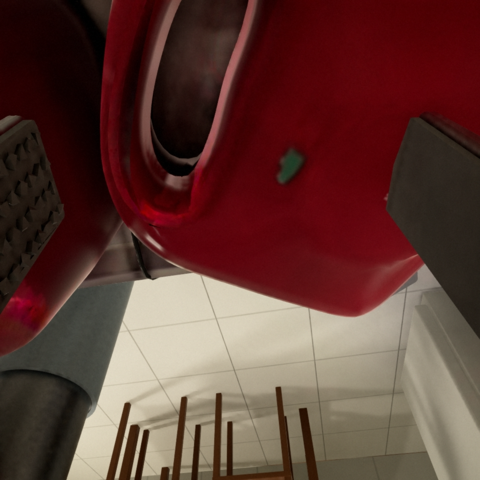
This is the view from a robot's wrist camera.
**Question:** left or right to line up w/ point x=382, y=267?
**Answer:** Right

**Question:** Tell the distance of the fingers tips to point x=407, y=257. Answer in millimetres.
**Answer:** 137 mm

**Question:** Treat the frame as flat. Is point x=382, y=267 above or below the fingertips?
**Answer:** Below

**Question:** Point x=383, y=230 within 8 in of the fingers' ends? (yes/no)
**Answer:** Yes

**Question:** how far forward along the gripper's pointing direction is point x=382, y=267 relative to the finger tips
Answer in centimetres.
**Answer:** 6.6 cm

